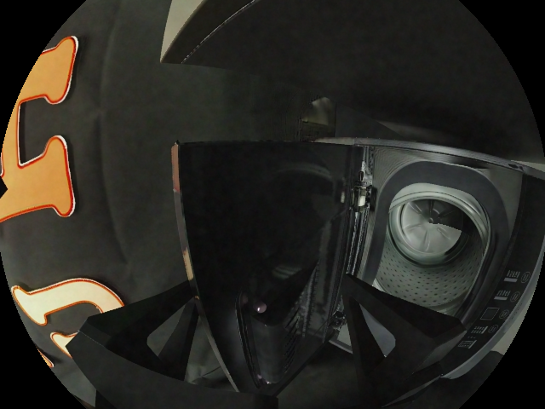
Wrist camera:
Q: How far from the camera would you say point [329, 297] is? Measure in mm. Return JSON.
A: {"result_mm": 295}
Q: Point [324, 210] is it farther from camera than the dark washing machine lid @ [288, 268]? Return JSON.
A: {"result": true}
Q: How far away does point [315, 344] sit from the point where this was shot? Measure in mm. Return JSON.
A: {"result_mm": 313}
Q: What's the distance to point [364, 66] from the camera position? Measure in mm. Return JSON.
A: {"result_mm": 91}
Q: In three-dimensional space, how far apart are point [364, 66] and the dark washing machine lid @ [288, 268]? Measure in mm. Return JSON.
A: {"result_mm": 169}
